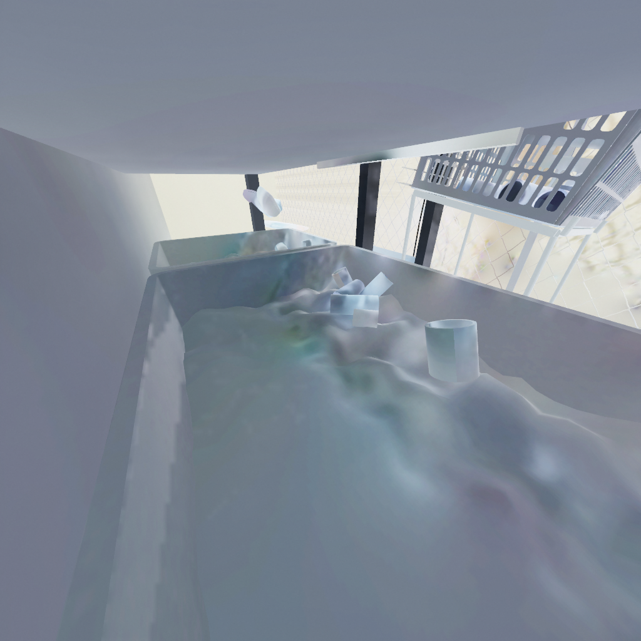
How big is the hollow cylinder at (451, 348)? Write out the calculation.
Real size ≈ 8.0 cm
Opposite edges: (450, 319), (453, 382)
Apparent size = √((453 − 450)² + (382 − 319)²) = 63 px
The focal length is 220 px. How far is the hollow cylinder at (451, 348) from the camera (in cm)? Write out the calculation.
Depth = focal length × real size / apparent size = 220 × 8.0 / 63 = 27.9 cm
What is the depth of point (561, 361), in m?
0.26
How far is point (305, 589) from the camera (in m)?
0.13
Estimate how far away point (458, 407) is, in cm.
24.4
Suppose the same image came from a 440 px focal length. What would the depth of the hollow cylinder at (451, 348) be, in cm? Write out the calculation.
Depth = focal length × real size / apparent size = 440 × 8.0 / 63 = 55.9 cm
